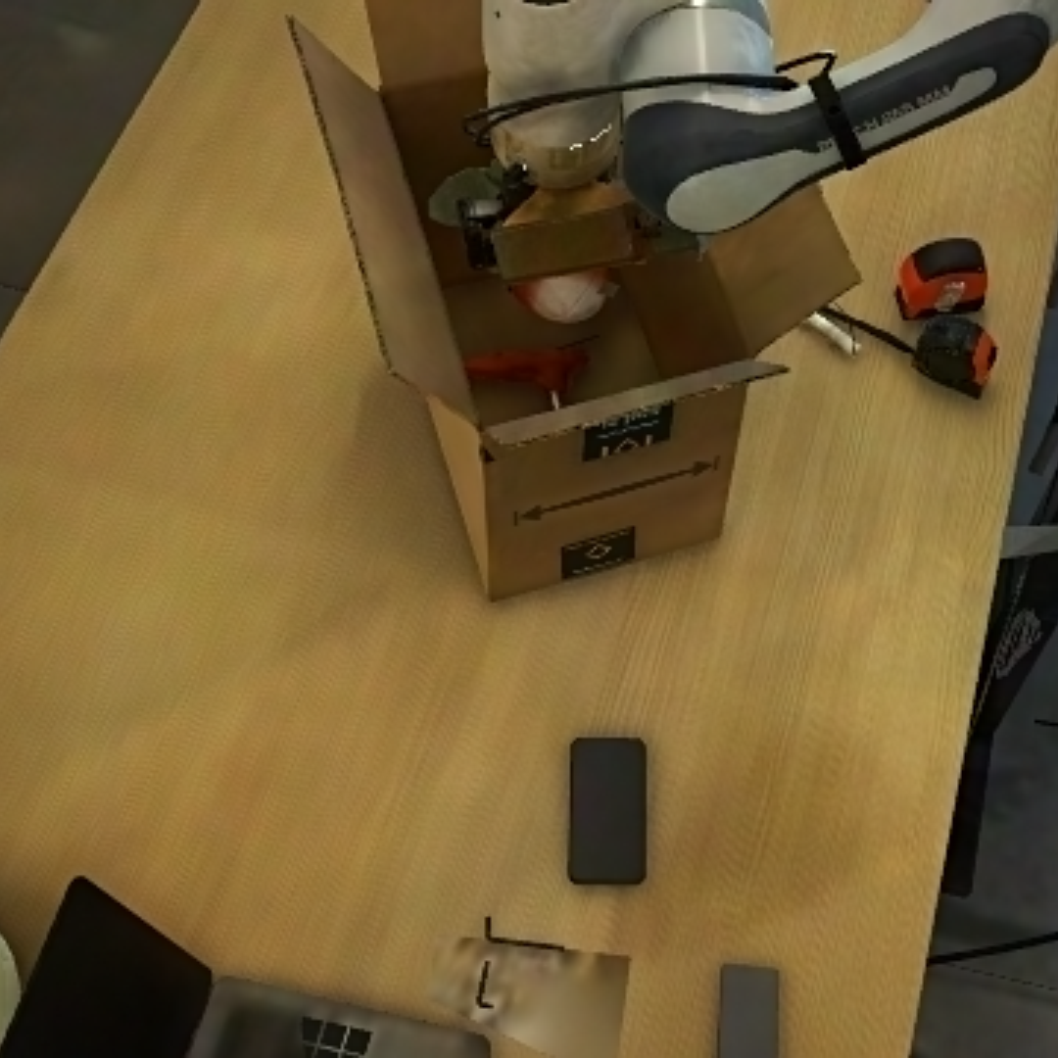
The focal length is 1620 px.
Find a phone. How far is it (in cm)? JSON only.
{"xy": [612, 803], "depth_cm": 126.8}
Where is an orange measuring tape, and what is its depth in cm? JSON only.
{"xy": [933, 274], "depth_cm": 148.3}
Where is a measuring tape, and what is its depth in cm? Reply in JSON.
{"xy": [959, 365], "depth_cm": 147.1}
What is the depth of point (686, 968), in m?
1.22
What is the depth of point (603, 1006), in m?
1.20
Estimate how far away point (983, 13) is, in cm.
91.3
